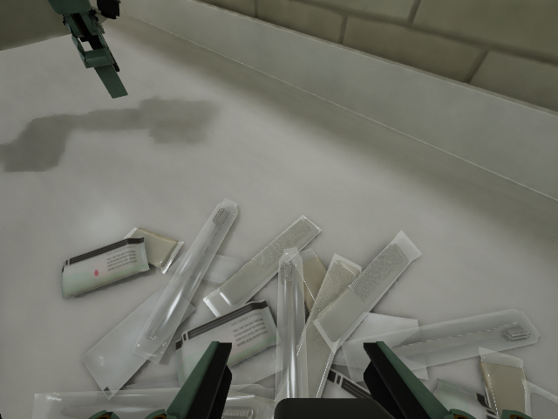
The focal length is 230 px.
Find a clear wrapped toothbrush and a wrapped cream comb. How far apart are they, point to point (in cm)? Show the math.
Clear wrapped toothbrush: at (293, 345), depth ≈ 20.4 cm
Wrapped cream comb: at (231, 298), depth ≈ 24.3 cm
Offset in the image plane ≈ 6.8 cm
Depth offset = 24.3 - 20.4 = 3.9 cm
Straight-line distance = √(offset in the image plane² + depth offset²) = √(6.8² + 3.9²) = 7.8 cm
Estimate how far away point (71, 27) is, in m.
0.286
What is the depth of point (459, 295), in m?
0.254
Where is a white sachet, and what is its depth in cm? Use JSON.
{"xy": [119, 367], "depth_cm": 20.9}
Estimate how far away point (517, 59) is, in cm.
28.5
